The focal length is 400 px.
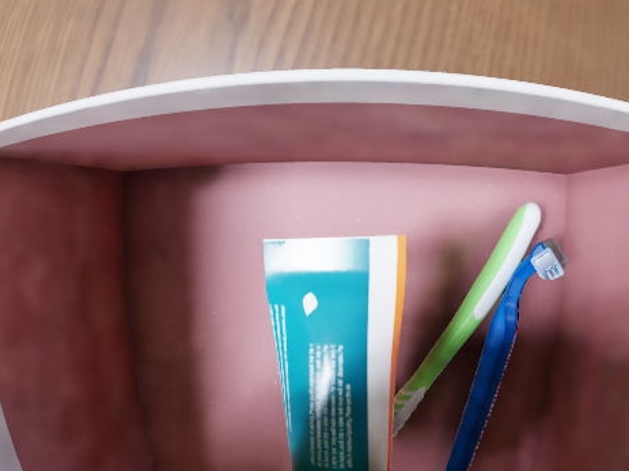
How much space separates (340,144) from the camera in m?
0.112

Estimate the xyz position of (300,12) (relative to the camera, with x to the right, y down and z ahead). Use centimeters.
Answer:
(-0.8, -9.2, 14.8)

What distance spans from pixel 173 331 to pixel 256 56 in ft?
0.389

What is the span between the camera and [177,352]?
0.525 feet

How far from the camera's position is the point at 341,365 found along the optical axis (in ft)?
0.267

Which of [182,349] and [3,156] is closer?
[3,156]

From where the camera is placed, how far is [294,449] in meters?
0.084

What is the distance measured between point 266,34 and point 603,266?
15.4cm

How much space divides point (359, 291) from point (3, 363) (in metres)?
0.106

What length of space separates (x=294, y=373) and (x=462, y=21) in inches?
5.77

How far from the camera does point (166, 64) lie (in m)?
0.156

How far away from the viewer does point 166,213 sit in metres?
0.157

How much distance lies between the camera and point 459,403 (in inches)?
5.77

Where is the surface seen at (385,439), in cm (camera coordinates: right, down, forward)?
(1.5, 4.6, 8.1)

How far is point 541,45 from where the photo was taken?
5.37 inches

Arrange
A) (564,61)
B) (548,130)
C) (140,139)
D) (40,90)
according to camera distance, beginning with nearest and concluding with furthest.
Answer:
(548,130) < (140,139) < (564,61) < (40,90)

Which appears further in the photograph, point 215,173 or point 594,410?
point 215,173

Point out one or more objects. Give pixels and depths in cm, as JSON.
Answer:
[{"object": "teal toothpaste tube", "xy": [341, 296], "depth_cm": 8.6}, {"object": "blue disposable razor", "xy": [487, 378], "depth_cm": 12.9}]
